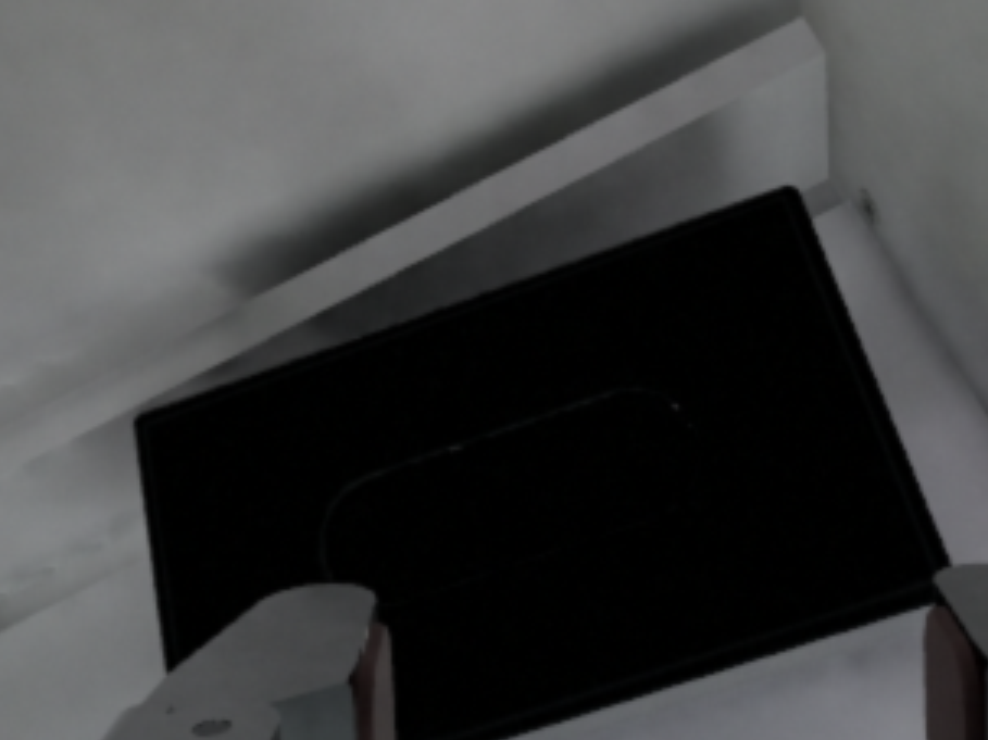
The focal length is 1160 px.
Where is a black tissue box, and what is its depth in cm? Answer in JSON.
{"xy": [585, 493], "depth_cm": 40.3}
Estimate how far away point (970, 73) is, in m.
0.26
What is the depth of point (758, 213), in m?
0.33
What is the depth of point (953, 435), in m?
0.39
